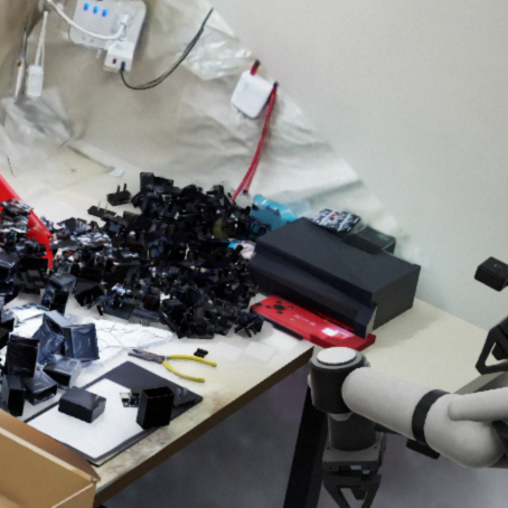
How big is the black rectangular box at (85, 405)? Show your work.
Physical span ≈ 6.4 cm
Opposite edges: (60, 396), (103, 412)
Apparent span = √((103 − 60)² + (412 − 396)²) = 46 px
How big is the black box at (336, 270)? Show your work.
Physical span ≈ 25.6 cm
Opposite edges: (259, 237), (412, 303)
Apparent span = √((412 − 259)² + (303 − 237)²) = 167 px
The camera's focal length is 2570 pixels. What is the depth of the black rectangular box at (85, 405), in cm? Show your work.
Distance from the camera = focal length × physical span / apparent span = 2570 × 6.4 / 46 = 357.6 cm
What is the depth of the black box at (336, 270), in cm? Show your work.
Distance from the camera = focal length × physical span / apparent span = 2570 × 25.6 / 167 = 394.0 cm
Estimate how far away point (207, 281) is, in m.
3.906
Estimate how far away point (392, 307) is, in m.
3.895
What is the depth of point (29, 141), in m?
4.229
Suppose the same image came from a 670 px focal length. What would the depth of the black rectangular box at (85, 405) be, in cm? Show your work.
Distance from the camera = focal length × physical span / apparent span = 670 × 6.4 / 46 = 93.2 cm
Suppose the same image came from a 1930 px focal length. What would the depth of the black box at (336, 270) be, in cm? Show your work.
Distance from the camera = focal length × physical span / apparent span = 1930 × 25.6 / 167 = 295.9 cm
